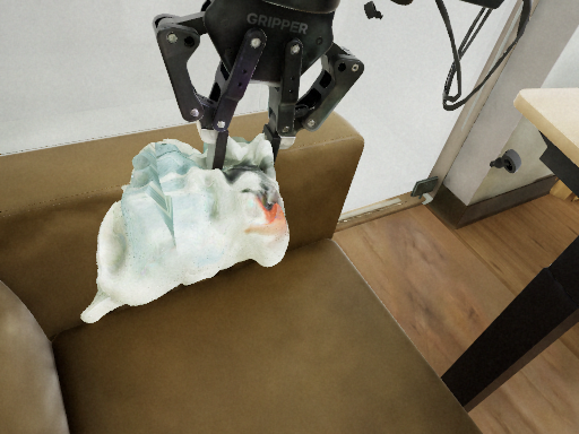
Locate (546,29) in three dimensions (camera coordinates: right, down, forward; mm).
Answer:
(689, -501, 1167)

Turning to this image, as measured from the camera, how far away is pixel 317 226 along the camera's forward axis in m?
0.81

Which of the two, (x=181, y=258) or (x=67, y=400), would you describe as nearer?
(x=181, y=258)

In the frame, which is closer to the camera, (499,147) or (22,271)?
(22,271)

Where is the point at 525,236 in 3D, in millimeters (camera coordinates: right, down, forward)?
(896, 75, 1655)

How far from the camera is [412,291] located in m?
1.39

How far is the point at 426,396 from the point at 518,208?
4.477 feet

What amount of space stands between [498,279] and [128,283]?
4.796 ft

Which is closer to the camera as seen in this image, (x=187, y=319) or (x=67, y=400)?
(x=67, y=400)

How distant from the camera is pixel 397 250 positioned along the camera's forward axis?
1.50 metres

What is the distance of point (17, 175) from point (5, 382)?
0.767 ft

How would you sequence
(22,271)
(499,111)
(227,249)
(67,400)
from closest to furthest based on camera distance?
1. (227,249)
2. (22,271)
3. (67,400)
4. (499,111)

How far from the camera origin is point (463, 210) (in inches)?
61.65

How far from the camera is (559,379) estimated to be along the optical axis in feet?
4.10

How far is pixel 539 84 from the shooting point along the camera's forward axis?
1.22 metres

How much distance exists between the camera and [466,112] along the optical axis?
56.92 inches

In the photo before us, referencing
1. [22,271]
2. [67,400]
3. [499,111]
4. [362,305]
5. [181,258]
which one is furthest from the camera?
[499,111]

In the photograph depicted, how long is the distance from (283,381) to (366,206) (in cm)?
106.2

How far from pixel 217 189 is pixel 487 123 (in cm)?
132.4

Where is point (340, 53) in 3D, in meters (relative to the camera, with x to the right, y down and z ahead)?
(0.034, -0.109, 0.292)

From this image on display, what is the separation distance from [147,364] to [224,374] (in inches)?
4.33

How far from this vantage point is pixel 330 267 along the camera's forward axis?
797mm

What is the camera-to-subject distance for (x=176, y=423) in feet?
1.86
